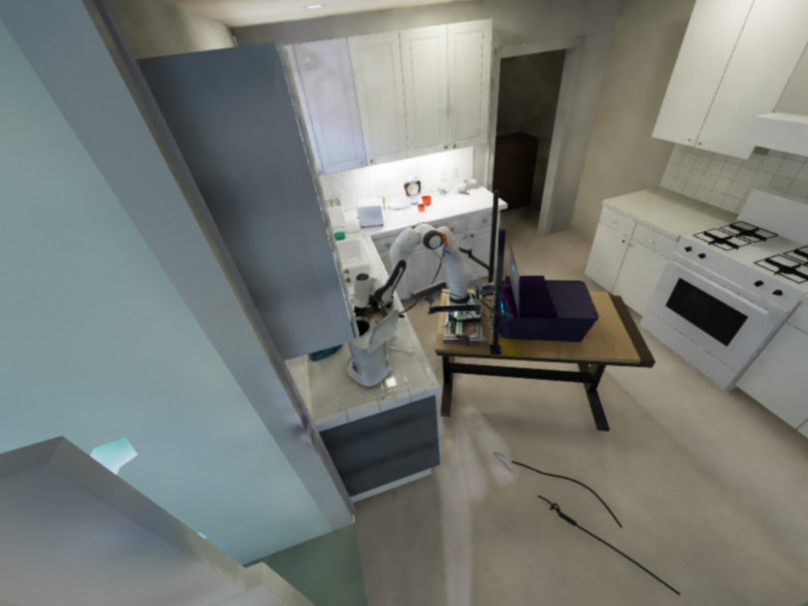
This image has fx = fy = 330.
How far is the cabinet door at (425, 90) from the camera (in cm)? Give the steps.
Actual size: about 38.0 cm
Edge pixels: (403, 93), (447, 89)
Size in pixels = sqrt((447 - 403)^2 + (93 - 89)^2) = 44 px
Depth = focal length * actual size / size in pixels = 330 * 38.0 / 44 = 285.0 cm
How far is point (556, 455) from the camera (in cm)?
220.8
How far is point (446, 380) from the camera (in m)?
2.638
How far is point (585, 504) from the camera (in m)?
1.976
